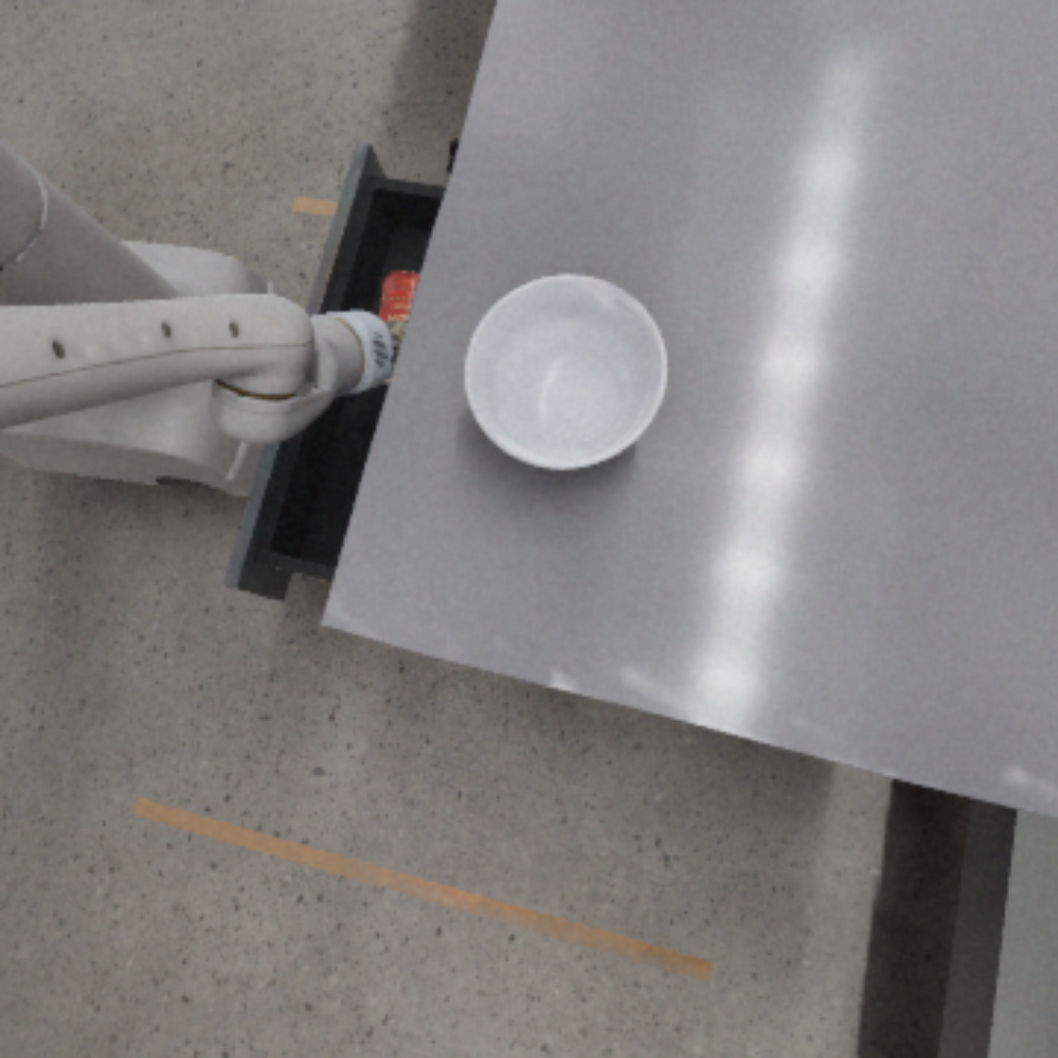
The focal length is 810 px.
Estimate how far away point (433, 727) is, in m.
1.438
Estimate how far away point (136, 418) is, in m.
1.268
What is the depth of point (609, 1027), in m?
1.322
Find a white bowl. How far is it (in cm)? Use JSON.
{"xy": [562, 374], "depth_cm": 57.9}
